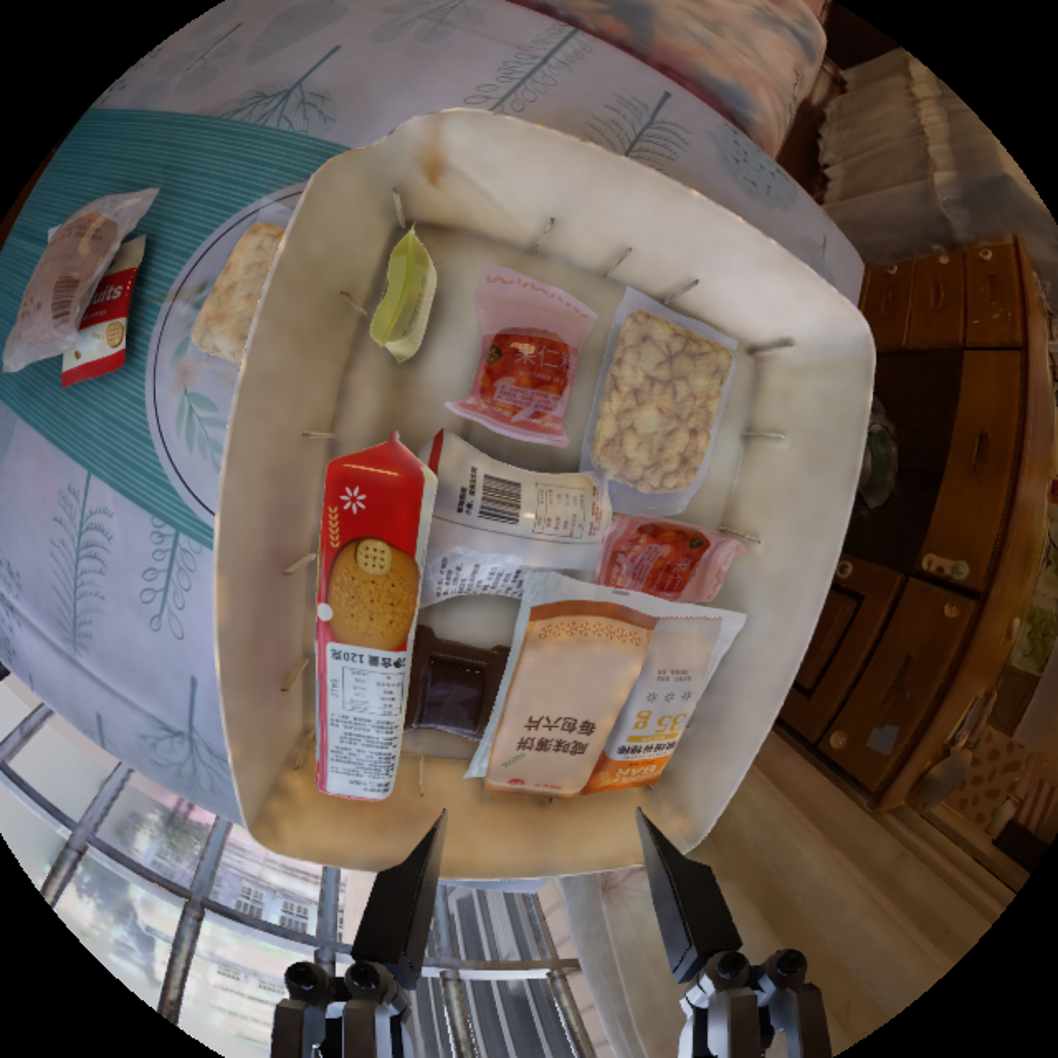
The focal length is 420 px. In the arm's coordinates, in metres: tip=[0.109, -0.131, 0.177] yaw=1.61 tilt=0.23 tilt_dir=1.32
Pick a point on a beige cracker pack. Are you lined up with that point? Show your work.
Beige cracker pack: at (551, 723)
Where the gripper would land: (490, 651)
Error right in the picture ≈ 0.024 m
Error up in the picture ≈ -0.022 m
Picture right, in the arm's axes = (cos(yaw), sin(yaw)) = (cos(1.61), sin(1.61)) = (-0.039, 0.999)
Picture up, in the arm's axes = (-sin(yaw), cos(yaw)) = (-0.999, -0.039)
Move = error right · picture right + error up · picture up = 0.024 · (-0.039, 0.999) + (-0.022) · (-0.999, -0.039) = (0.021, 0.025) m
Goal = tip + move = (0.109, -0.131) + (0.021, 0.025) = (0.130, -0.106) m
Length of the move = √(0.021² + 0.025²) = 0.033 m
Lined up (within 0.02 m)? 0.033 ≥ 0.02, so no
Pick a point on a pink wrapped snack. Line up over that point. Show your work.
Pink wrapped snack: at (533, 379)
Where the gripper would land: (490, 651)
Error right in the picture ≈ 0.018 m
Error up in the picture ≈ 0.138 m
Picture right, in the arm's axes = (cos(yaw), sin(yaw)) = (cos(1.61), sin(1.61)) = (-0.039, 0.999)
Picture up, in the arm's axes = (-sin(yaw), cos(yaw)) = (-0.999, -0.039)
Move = error right · picture right + error up · picture up = 0.018 · (-0.039, 0.999) + 0.138 · (-0.999, -0.039) = (-0.139, 0.013) m
Goal = tip + move = (0.109, -0.131) + (-0.139, 0.013) = (-0.030, -0.118) m
Length of the move = √((-0.139)² + 0.013²) = 0.140 m
Lined up before moving (within 0.02 m)? 0.140 ≥ 0.02, so no
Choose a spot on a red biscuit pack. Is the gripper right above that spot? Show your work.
Red biscuit pack: at (351, 620)
Where the gripper would land: (490, 651)
Error right in the picture ≈ -0.059 m
Error up in the picture ≈ 0.048 m
Picture right, in the arm's axes = (cos(yaw), sin(yaw)) = (cos(1.61), sin(1.61)) = (-0.039, 0.999)
Picture up, in the arm's axes = (-sin(yaw), cos(yaw)) = (-0.999, -0.039)
Move = error right · picture right + error up · picture up = -0.059 · (-0.039, 0.999) + 0.048 · (-0.999, -0.039) = (-0.046, -0.061) m
Goal = tip + move = (0.109, -0.131) + (-0.046, -0.061) = (0.063, -0.192) m
Length of the move = √((-0.046)² + (-0.061)²) = 0.076 m
Lined up (within 0.02 m)? 0.076 ≥ 0.02, so no
